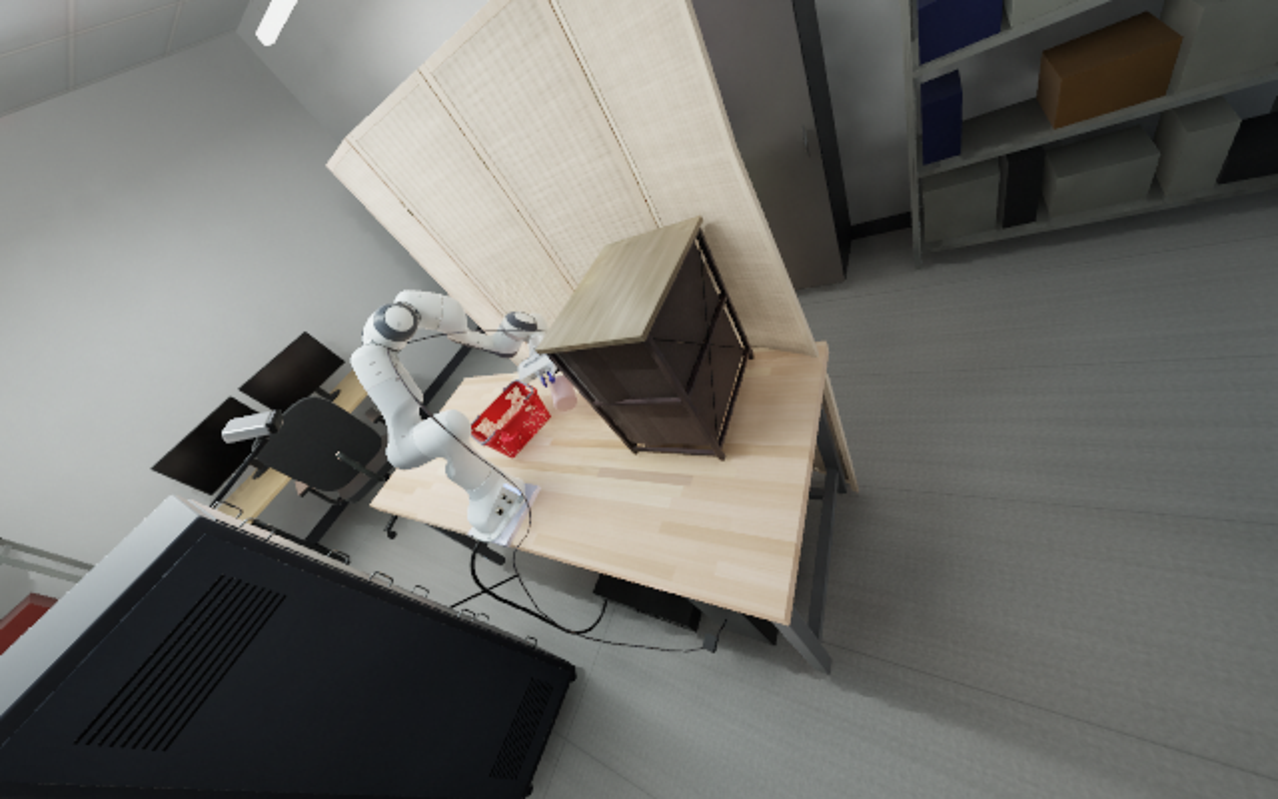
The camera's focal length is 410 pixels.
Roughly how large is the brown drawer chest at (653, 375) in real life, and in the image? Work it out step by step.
Real size ≈ 61.7 cm
Opposite edges: (604, 246), (684, 455)
Apparent size = √((684 - 604)² + (455 - 246)²) = 224 px
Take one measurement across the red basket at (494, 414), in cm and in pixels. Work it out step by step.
Real size ≈ 24.8 cm
Opposite edges: (487, 445), (536, 393)
Apparent size = √((536 - 487)² + (445 - 393)²) = 71 px
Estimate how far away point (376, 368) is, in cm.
106.8
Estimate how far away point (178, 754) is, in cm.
79.9
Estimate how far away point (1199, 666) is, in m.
1.001
